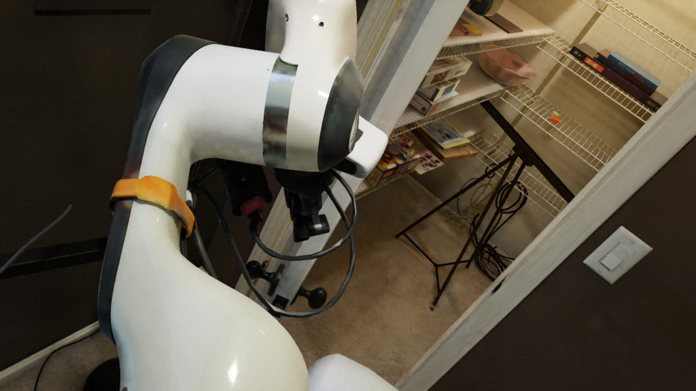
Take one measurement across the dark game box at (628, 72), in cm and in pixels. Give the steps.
Real size ~ 28.7 cm
Edges: (598, 52), (655, 91)
Size in pixels = sqrt((655 - 598)**2 + (91 - 52)**2) = 69 px
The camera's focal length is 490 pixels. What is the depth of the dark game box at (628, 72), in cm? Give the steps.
Depth = focal length * real size / size in pixels = 490 * 28.7 / 69 = 203.8 cm
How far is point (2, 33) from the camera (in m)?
0.770
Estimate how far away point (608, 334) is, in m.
1.111
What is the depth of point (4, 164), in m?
0.933
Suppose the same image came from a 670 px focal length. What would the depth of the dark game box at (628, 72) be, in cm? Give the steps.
Depth = focal length * real size / size in pixels = 670 * 28.7 / 69 = 278.7 cm
